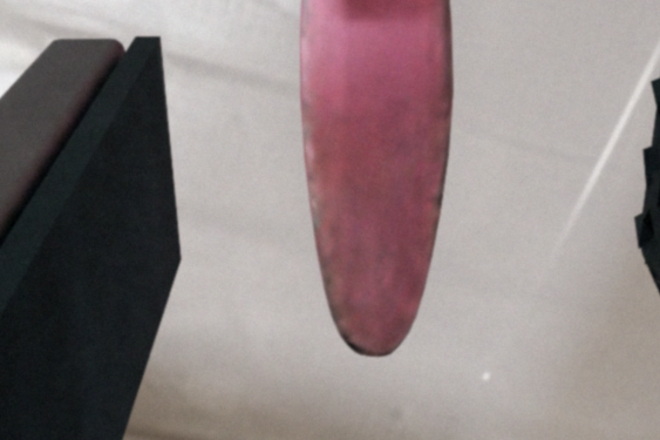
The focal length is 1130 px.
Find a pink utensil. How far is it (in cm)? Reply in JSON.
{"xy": [386, 210], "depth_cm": 15.4}
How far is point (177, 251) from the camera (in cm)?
9.7
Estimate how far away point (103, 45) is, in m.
0.09
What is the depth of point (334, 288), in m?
0.16
